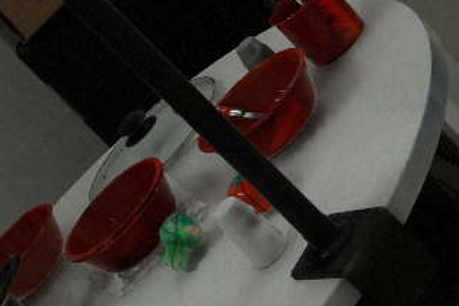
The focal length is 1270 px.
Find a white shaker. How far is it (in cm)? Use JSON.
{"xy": [257, 239], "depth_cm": 123.8}
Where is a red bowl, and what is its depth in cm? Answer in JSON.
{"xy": [144, 179], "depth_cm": 157.4}
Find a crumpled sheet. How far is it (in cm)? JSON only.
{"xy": [120, 287], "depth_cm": 148.6}
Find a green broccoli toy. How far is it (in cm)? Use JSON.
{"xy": [185, 230], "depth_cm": 138.2}
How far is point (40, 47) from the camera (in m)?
2.024
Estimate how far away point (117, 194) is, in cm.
159.6
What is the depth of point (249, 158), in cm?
112.3
